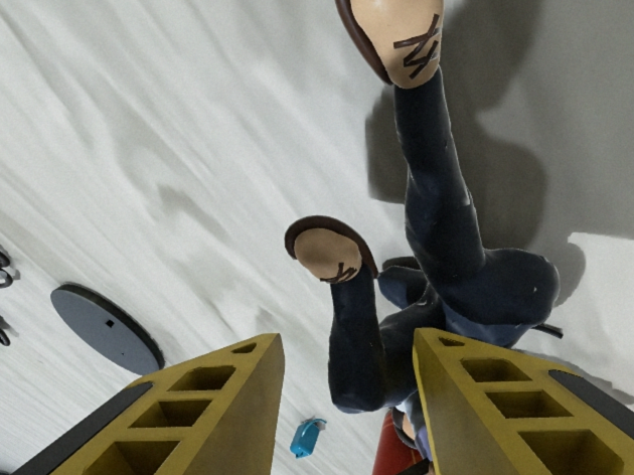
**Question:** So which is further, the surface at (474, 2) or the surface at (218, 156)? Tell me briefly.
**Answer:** I'd go with the surface at (218, 156).

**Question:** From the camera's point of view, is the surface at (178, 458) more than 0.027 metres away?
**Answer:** Yes.

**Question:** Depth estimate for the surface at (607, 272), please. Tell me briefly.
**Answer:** About 0.123 metres.

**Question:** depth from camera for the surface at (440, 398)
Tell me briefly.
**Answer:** 0.069 metres.

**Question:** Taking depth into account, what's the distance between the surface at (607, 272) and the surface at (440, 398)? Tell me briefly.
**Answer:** roughly 0.110 metres

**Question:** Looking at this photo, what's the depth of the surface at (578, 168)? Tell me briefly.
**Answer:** The camera is 0.108 metres from the surface at (578, 168).

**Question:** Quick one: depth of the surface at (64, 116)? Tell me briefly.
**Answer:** The camera is 0.186 metres from the surface at (64, 116).

